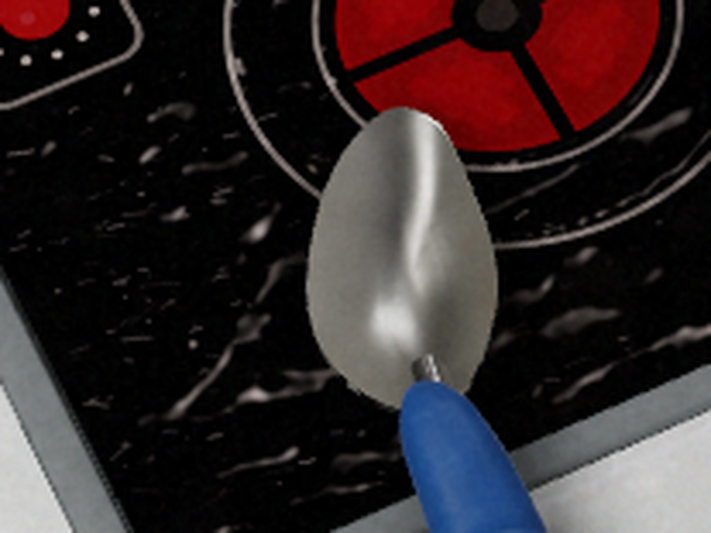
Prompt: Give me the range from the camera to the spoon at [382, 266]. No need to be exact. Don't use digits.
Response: Seventy-four centimetres.

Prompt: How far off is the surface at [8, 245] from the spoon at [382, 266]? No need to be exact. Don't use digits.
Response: Seven centimetres.

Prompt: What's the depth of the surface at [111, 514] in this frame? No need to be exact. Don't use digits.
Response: Seventy-two centimetres.

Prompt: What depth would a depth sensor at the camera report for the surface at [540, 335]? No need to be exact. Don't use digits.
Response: Seventy-three centimetres.

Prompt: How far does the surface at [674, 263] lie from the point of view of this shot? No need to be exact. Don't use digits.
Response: Seventy-four centimetres.

